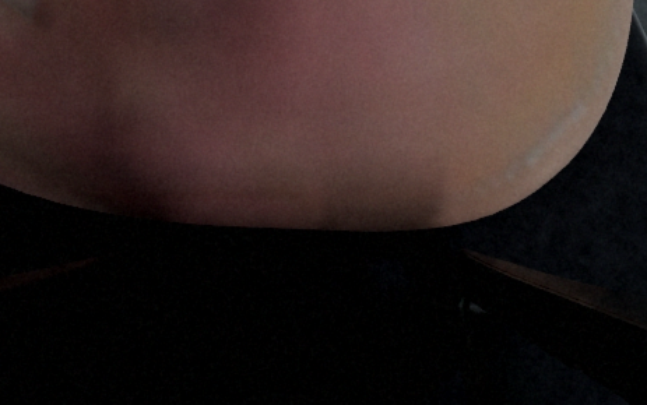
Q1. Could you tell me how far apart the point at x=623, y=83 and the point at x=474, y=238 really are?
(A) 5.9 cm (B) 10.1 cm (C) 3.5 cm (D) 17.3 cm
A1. A

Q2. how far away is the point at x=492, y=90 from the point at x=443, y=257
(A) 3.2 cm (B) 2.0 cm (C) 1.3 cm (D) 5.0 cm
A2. D

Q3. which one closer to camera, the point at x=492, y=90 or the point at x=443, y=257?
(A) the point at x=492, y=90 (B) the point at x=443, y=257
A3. A

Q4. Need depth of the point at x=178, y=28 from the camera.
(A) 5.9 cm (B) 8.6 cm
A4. A

